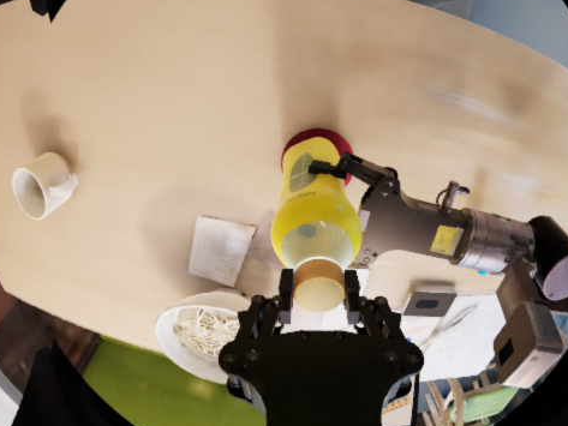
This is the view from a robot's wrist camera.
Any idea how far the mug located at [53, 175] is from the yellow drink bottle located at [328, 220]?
408 millimeters
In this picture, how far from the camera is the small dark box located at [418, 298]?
449 millimeters
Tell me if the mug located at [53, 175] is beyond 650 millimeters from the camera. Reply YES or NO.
NO
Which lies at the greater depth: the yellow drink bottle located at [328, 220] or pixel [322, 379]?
the yellow drink bottle located at [328, 220]
